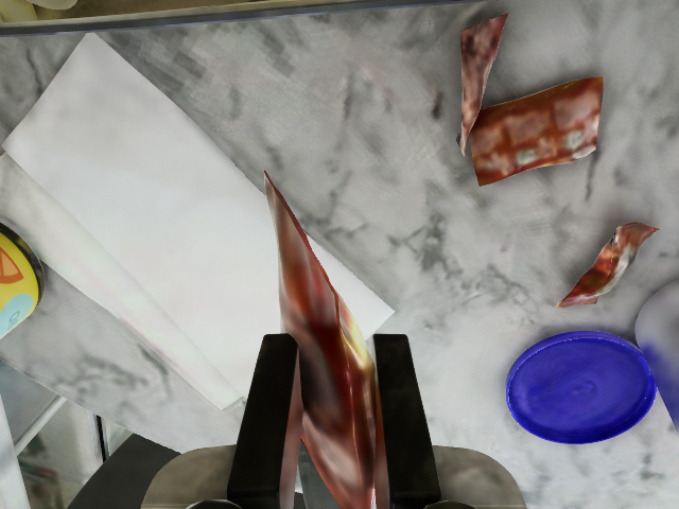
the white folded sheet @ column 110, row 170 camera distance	28 centimetres.
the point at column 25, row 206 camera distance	30 centimetres.
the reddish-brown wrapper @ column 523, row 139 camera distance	24 centimetres.
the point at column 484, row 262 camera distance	28 centimetres.
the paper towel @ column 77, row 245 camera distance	31 centimetres.
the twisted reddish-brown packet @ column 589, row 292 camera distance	26 centimetres.
